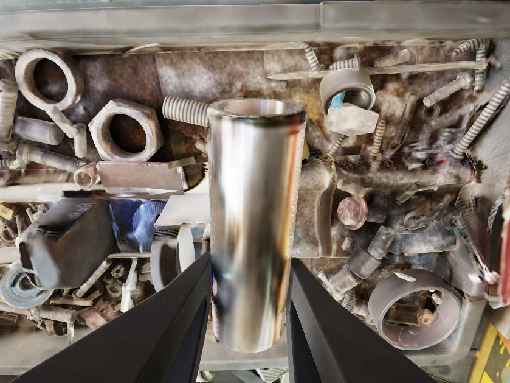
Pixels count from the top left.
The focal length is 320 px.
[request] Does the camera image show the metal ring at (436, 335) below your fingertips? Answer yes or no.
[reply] Yes
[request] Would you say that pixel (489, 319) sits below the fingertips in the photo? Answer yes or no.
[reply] Yes
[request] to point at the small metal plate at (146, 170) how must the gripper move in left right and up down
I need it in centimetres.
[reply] Left: 6.4 centimetres, up: 0.2 centimetres
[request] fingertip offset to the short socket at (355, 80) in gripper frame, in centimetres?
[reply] Right: 4.9 centimetres, up: 5.2 centimetres, forward: 8.1 centimetres
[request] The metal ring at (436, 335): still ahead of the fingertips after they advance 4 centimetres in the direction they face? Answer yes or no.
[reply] Yes
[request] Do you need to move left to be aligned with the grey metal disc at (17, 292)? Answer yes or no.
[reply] Yes
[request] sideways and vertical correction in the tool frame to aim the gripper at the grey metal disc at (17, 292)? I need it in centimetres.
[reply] Left: 16.4 centimetres, down: 8.6 centimetres
